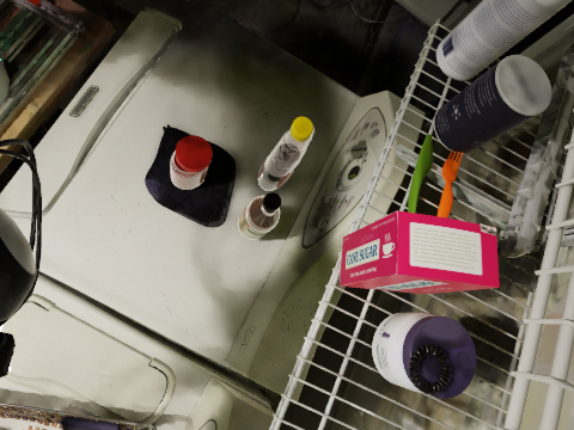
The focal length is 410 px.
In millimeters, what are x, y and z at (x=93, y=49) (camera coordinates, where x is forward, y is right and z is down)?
(959, -452, -388)

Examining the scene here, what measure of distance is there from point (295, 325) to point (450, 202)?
0.35 m

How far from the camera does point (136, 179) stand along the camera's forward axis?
0.82 metres

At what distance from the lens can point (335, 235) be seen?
768 millimetres

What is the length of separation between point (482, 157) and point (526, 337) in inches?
36.83

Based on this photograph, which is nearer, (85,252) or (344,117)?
(85,252)

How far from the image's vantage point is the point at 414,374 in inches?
18.12

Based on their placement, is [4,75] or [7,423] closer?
[7,423]

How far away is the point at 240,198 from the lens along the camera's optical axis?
0.87m

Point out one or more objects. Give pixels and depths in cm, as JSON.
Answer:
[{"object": "clear bottle", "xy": [280, 171], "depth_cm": 77.5}, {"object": "pink sugar box", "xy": [441, 250], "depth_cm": 43.3}, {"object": "white bottle", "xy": [486, 41], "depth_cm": 59.1}, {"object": "dark blue canister", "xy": [468, 124], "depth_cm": 58.2}, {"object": "long ridged strip", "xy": [536, 166], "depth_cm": 66.5}]

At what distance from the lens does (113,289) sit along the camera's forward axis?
0.77 meters

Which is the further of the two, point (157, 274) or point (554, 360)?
point (157, 274)

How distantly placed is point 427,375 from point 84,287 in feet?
1.98

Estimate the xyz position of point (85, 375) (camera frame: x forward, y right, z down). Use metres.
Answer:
(0.712, -0.350, 0.279)

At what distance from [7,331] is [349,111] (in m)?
0.81

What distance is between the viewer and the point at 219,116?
2.944 feet

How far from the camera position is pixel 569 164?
0.742 ft

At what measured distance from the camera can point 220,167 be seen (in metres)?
0.86
